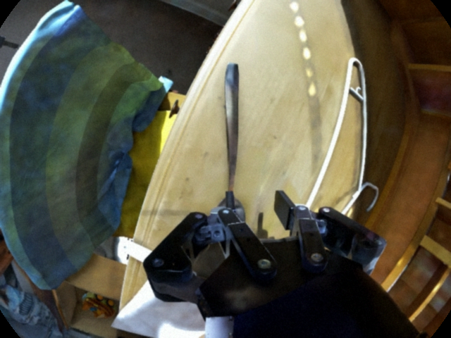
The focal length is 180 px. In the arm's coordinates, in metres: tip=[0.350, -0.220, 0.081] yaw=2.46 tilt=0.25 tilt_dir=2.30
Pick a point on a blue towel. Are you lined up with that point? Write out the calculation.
Blue towel: at (49, 174)
Where the gripper would land: (238, 182)
Offset right in the image ≈ -0.285 m
Offset up in the image ≈ 0.013 m
Image right, in the arm's axes = (cos(yaw), sin(yaw)) = (cos(2.46), sin(2.46)) = (-0.777, 0.630)
Image up, in the arm's axes = (-sin(yaw), cos(yaw)) = (-0.630, -0.777)
Move = offset right × image right + offset up × image up = -0.285 × (-0.777, 0.630) + 0.013 × (-0.630, -0.777) = (0.213, -0.190) m
Goal = tip + move = (0.350, -0.220) + (0.213, -0.190) = (0.563, -0.410) m
Length of the move = √(0.213² + (-0.190)²) = 0.285 m
Lined up (within 0.02 m)? 0.285 ≥ 0.02, so no
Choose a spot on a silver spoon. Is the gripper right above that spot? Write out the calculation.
Silver spoon: at (229, 97)
Where the gripper would land: (238, 182)
Offset right in the image ≈ -0.013 m
Offset up in the image ≈ 0.096 m
Image right, in the arm's axes = (cos(yaw), sin(yaw)) = (cos(2.46), sin(2.46)) = (-0.777, 0.630)
Image up, in the arm's axes = (-sin(yaw), cos(yaw)) = (-0.630, -0.777)
Move = offset right × image right + offset up × image up = -0.013 × (-0.777, 0.630) + 0.096 × (-0.630, -0.777) = (-0.050, -0.083) m
Goal = tip + move = (0.350, -0.220) + (-0.050, -0.083) = (0.300, -0.303) m
Length of the move = √((-0.050)² + (-0.083)²) = 0.097 m
Lined up (within 0.02 m)? 0.097 ≥ 0.02, so no
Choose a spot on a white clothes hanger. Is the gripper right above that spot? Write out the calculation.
White clothes hanger: at (343, 104)
Where the gripper would land: (238, 182)
Offset right in the image ≈ 0.160 m
Offset up in the image ≈ 0.104 m
Image right, in the arm's axes = (cos(yaw), sin(yaw)) = (cos(2.46), sin(2.46)) = (-0.777, 0.630)
Image up, in the arm's axes = (-sin(yaw), cos(yaw)) = (-0.630, -0.777)
Move = offset right × image right + offset up × image up = 0.160 × (-0.777, 0.630) + 0.104 × (-0.630, -0.777) = (-0.190, 0.020) m
Goal = tip + move = (0.350, -0.220) + (-0.190, 0.020) = (0.160, -0.200) m
Length of the move = √((-0.190)² + 0.020²) = 0.191 m
Lined up (within 0.02 m)? 0.191 ≥ 0.02, so no
